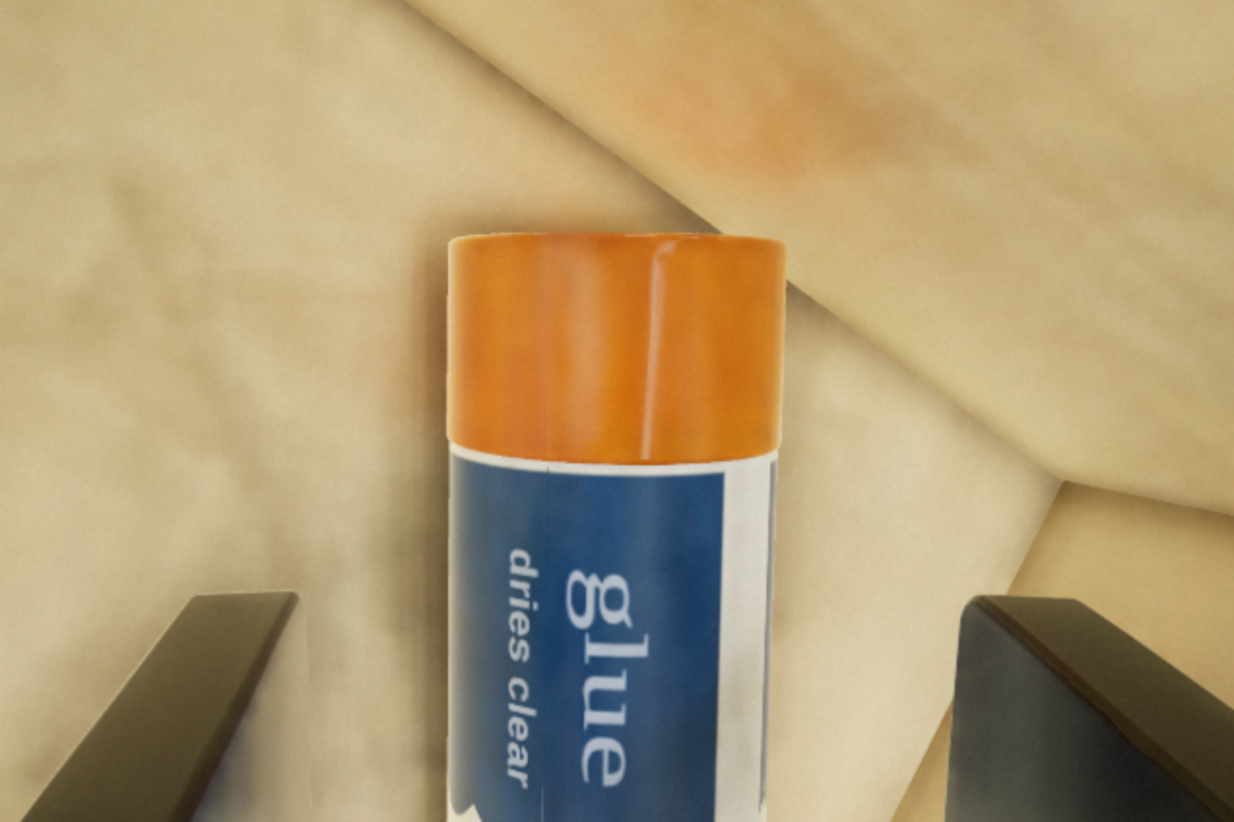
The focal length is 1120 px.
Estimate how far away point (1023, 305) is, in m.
0.089
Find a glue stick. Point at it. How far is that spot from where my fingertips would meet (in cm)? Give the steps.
Where the fingertips would meet: at (625, 712), depth ≈ 7.6 cm
Glue stick: at (573, 681), depth ≈ 8.1 cm
Ahead = object depth - fingertip depth = 8.1 - 7.6 = 0.5 cm
Right of the fingertips ≈ -0.3 cm
Down from the fingertips ≈ -0.1 cm
Total distance = √(ahead² + right² + down²) = √(0.5² + (-0.3)² + (-0.1)²) = 0.6 cm
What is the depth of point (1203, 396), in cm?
8.7
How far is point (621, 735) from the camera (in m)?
0.081
